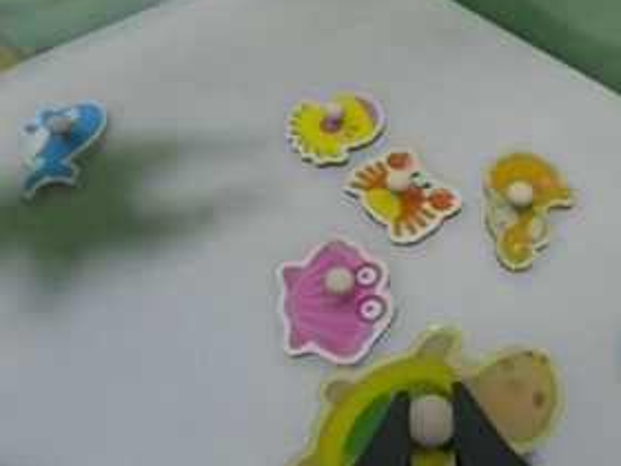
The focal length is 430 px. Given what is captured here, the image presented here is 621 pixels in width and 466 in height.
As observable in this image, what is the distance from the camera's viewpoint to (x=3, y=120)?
1.136 ft

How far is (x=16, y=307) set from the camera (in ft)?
0.82

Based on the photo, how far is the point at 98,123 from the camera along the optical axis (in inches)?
12.33

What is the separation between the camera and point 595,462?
0.13m

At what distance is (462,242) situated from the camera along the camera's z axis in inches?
7.60

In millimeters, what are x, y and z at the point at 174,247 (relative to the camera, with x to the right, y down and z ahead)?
(-57, 10, 244)

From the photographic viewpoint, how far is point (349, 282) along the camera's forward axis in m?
0.18

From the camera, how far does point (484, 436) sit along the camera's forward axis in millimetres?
70

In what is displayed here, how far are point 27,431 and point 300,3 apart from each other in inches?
12.20

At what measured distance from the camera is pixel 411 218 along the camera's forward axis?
205 millimetres

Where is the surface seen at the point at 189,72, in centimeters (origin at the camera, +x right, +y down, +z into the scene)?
(-6.5, -10.4, 33.0)

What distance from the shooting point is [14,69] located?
1.216 feet

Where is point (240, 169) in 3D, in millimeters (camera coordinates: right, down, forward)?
(-27, -32, 263)
